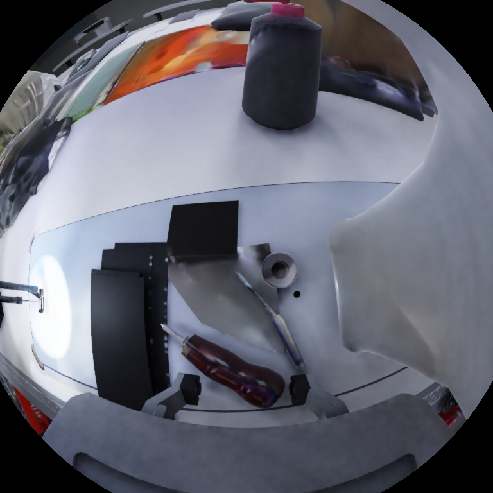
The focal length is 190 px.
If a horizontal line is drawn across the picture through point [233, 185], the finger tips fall below it.
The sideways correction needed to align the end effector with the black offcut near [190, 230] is 4 centimetres to the left.
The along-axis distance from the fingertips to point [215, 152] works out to 7 centimetres.
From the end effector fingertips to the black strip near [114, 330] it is 11 centimetres.
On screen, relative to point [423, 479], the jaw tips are higher.
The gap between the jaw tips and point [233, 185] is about 15 centimetres.
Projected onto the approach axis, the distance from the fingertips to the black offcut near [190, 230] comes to 5 centimetres.
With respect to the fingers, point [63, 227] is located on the left.
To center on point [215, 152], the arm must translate left.
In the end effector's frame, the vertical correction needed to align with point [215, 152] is 17 centimetres up.
